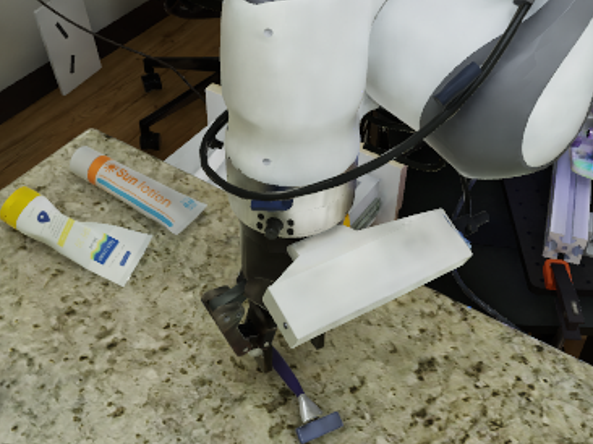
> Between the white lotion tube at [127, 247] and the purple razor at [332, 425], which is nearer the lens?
purple razor
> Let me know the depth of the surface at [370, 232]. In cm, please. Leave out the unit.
51.3
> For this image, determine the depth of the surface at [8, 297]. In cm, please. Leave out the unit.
75.2
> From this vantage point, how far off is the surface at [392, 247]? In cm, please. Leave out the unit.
50.6
